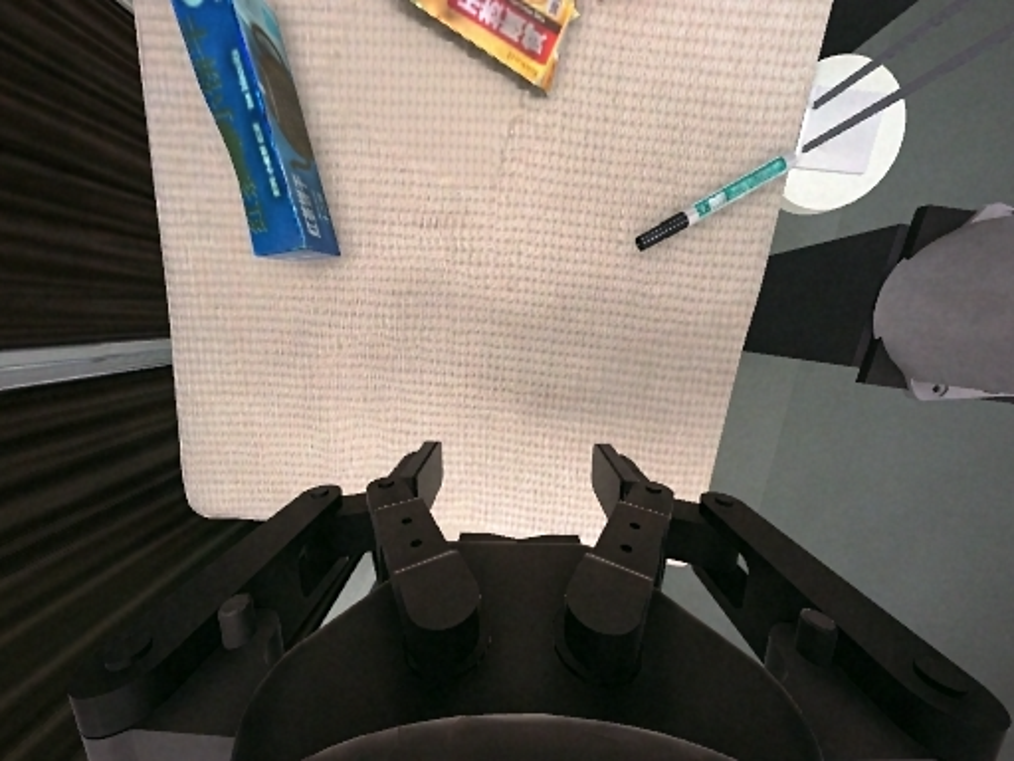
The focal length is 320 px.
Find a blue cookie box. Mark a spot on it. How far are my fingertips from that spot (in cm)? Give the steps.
Where the fingertips would meet: at (517, 463), depth ≈ 14.9 cm
Blue cookie box: at (248, 106), depth ≈ 24.6 cm
Ahead = object depth − fingertip depth = 24.6 − 14.9 = 9.7 cm
Right of the fingertips ≈ -20.5 cm
Down from the fingertips ≈ -25.0 cm
Total distance = √(ahead² + right² + down²) = √(9.7² + (-20.5)² + (-25.0)²) = 33.8 cm
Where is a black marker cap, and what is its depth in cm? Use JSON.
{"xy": [652, 234], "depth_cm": 29.3}
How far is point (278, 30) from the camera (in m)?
0.275
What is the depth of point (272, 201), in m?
0.260
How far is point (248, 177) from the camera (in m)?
0.259
